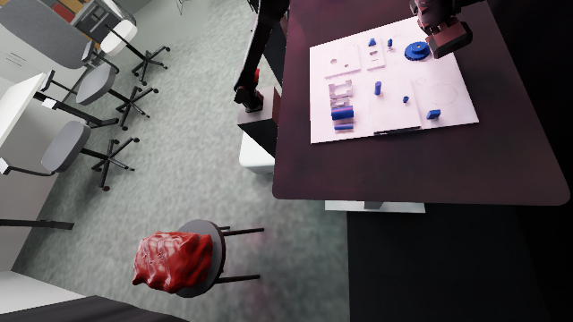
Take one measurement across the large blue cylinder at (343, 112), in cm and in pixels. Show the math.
True size ≈ 6.1 cm
Endpoints: (330, 115), (353, 111)
Apparent size = √((353 − 330)² + (115 − 111)²) = 23 px
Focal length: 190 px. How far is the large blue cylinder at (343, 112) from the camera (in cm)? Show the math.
Depth = focal length × true size ÷ apparent size = 190 × 6.1 ÷ 23 = 50.4 cm
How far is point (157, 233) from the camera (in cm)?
81.2
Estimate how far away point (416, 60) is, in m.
0.529
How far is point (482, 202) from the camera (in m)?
0.384
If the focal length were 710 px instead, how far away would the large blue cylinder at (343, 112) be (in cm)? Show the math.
Depth = focal length × true size ÷ apparent size = 710 × 6.1 ÷ 23 = 188.3 cm
